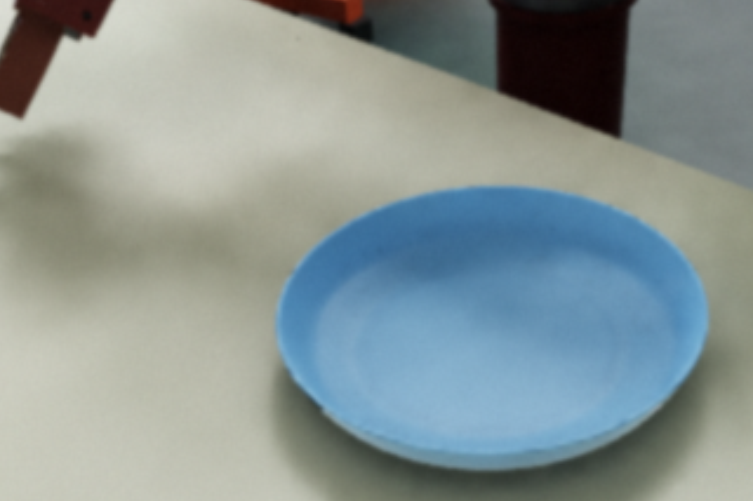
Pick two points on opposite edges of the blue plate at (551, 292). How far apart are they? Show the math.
True span ≈ 19.3 cm
Opposite edges: (275, 328), (708, 328)
Apparent span = 708 − 275 = 433 px
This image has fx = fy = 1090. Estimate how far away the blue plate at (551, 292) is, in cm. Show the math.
Depth = focal length × true span ÷ apparent span = 1090 × 19.3 ÷ 433 = 48.6 cm
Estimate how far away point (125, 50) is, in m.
0.78
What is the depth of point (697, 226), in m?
0.58
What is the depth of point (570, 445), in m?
0.42
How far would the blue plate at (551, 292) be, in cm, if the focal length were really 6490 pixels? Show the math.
Depth = focal length × true span ÷ apparent span = 6490 × 19.3 ÷ 433 = 289.3 cm
